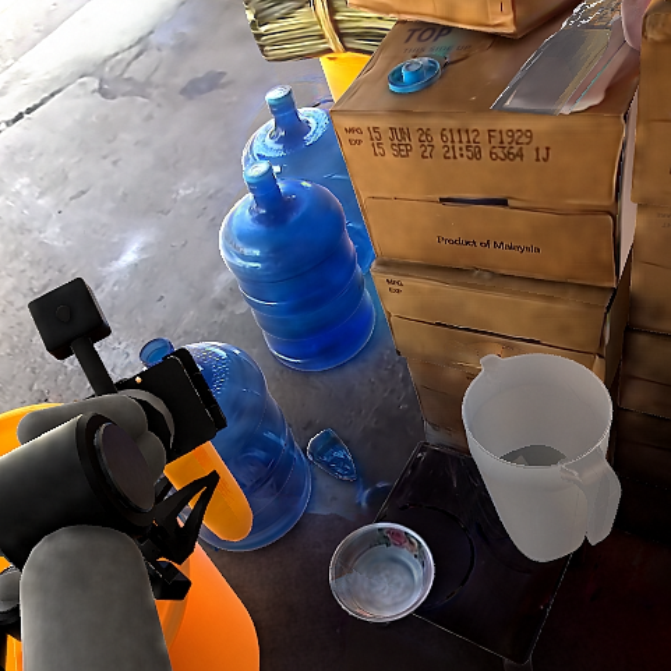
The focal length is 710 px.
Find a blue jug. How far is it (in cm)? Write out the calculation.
Position in the image: (295, 290)
Endpoints: (240, 292), (348, 236)
Span in the image = sqrt((348 - 240)**2 + (292 - 236)**2) = 122 px
Physical span ~ 25.4 cm
Depth = focal length * physical span / span in the image = 710 * 25.4 / 122 = 147.8 cm
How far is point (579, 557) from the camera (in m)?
1.147
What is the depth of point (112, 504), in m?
0.309
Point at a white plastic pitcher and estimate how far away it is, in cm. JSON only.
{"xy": [529, 438], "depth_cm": 101.5}
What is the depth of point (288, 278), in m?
1.382
